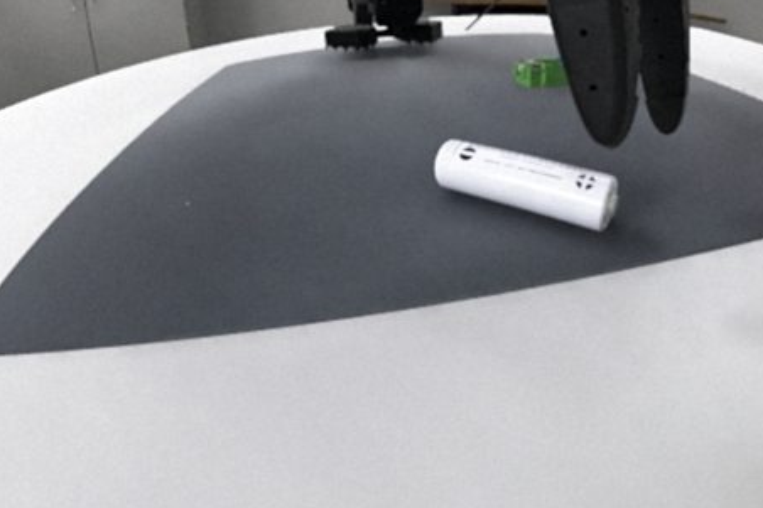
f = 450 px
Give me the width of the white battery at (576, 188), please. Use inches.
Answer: My estimate is 0.5 inches.
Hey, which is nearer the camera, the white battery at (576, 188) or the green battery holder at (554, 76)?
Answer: The white battery sits closer.
